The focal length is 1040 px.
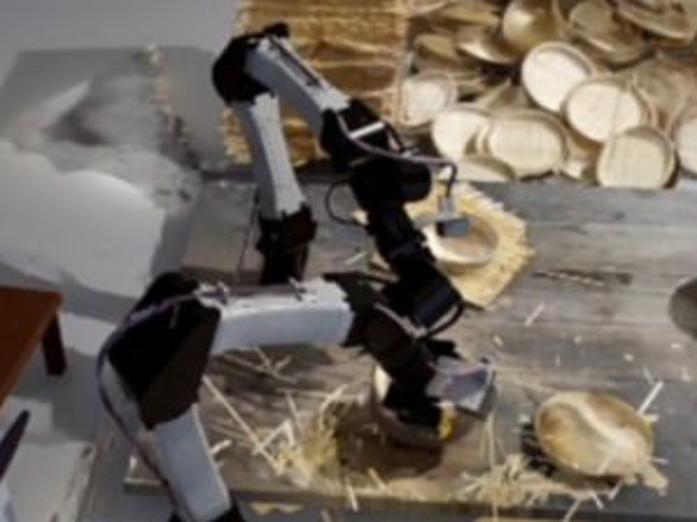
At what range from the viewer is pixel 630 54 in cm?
223.6

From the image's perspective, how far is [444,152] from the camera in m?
2.205

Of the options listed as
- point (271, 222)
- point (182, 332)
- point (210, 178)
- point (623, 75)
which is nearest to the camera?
point (182, 332)

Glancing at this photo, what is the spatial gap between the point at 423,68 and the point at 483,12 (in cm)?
19.8

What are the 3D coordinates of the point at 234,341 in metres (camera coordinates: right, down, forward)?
(-0.116, 0.082, 1.044)

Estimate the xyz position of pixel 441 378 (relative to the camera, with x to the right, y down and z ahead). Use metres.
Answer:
(0.110, 0.140, 1.241)

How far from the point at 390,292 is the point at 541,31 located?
4.740ft

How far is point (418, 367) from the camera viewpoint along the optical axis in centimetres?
122.8

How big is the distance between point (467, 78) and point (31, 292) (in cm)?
118.4

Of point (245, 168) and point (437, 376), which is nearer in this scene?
point (437, 376)

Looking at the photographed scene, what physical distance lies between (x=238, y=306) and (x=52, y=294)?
671 mm

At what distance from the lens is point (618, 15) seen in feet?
7.172

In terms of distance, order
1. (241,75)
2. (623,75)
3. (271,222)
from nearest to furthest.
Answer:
(241,75)
(271,222)
(623,75)

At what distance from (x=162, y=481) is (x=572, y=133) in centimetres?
144.9

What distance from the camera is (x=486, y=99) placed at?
237.1cm

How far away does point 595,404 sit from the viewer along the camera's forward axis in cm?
155.8

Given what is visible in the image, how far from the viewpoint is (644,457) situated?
4.849 ft

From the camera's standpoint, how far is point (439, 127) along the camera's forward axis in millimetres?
2272

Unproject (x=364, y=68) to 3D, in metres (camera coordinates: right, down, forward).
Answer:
(0.029, -0.365, 1.987)

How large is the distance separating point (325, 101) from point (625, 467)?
66.3 cm

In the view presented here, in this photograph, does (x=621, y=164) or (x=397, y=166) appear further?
(x=621, y=164)

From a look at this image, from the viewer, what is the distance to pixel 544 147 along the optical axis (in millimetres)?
2189
